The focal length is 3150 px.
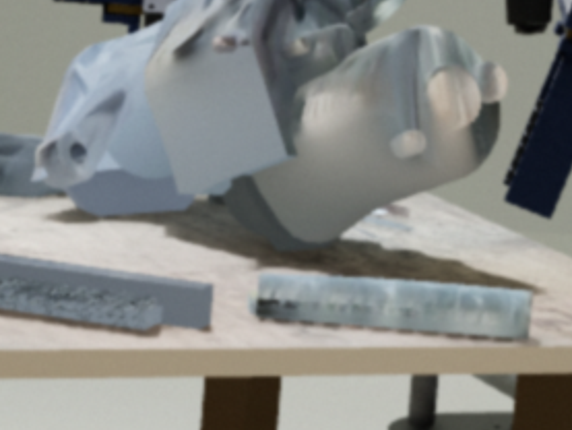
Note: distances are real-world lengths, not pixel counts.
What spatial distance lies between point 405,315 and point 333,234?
209mm

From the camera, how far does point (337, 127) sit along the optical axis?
1.829 meters

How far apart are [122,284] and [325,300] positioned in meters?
0.111

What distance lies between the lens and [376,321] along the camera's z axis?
1708 millimetres

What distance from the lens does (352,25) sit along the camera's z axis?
1869 mm

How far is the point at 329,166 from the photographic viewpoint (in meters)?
1.844

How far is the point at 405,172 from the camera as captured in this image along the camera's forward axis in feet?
5.962

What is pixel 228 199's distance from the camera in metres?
1.922

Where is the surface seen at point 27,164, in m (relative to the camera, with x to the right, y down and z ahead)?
(-0.166, -0.033, 2.031)

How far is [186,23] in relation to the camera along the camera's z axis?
75.73 inches

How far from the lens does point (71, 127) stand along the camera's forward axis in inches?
77.51

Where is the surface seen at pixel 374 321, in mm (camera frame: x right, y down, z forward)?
(48, 58, 1708)

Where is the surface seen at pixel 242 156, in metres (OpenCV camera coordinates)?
(-0.026, -0.035, 1.880)

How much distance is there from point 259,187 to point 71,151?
0.135 m

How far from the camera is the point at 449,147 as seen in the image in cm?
181.9

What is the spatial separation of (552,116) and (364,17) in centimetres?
22.5
